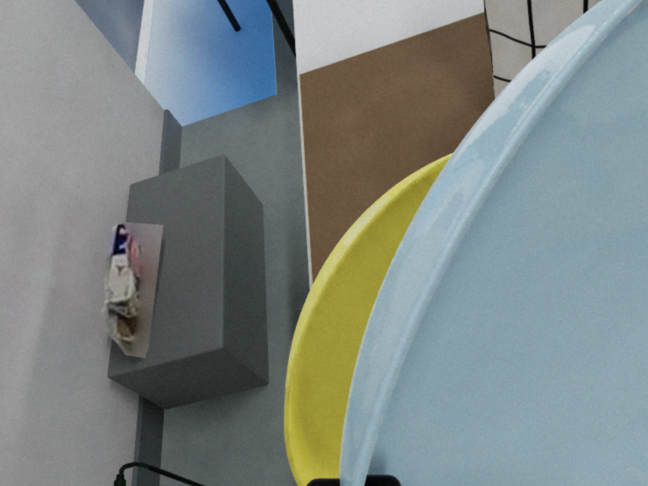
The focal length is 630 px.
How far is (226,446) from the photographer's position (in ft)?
4.28

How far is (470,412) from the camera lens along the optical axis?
11.4 cm

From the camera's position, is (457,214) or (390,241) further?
(390,241)

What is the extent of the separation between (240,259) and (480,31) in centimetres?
88.4

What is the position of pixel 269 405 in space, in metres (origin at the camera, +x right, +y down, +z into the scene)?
(-0.113, 0.338, 1.317)

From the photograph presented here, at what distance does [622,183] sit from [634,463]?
0.271 ft

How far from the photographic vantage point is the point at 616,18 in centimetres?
7.1

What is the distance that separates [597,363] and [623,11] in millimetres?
83

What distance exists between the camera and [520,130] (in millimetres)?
70

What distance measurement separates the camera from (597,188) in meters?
0.11

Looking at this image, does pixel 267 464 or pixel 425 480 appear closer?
pixel 425 480

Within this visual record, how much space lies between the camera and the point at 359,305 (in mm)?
239

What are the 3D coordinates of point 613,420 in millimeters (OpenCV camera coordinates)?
(67, 41, 143)

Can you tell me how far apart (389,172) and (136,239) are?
84.7cm

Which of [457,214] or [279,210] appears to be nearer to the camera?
[457,214]

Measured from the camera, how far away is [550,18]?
1.284 feet

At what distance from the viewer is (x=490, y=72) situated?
55.6 cm
